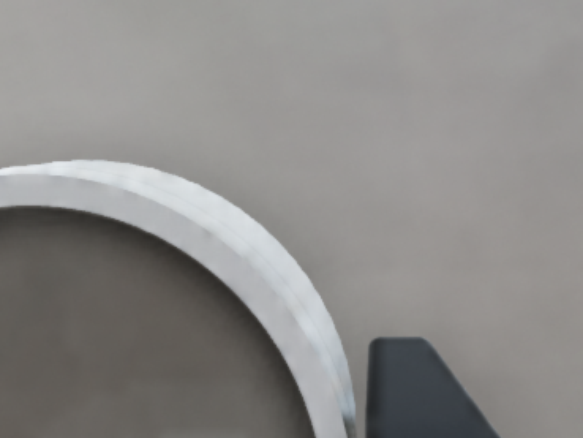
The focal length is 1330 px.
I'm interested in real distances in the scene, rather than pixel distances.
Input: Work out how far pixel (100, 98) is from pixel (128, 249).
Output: roughly 4.8 cm
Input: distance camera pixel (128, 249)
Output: roughly 9.5 cm
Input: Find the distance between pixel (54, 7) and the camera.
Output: roughly 13.9 cm
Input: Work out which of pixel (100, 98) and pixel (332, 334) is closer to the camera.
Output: pixel (332, 334)
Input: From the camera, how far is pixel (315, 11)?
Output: roughly 13.7 cm
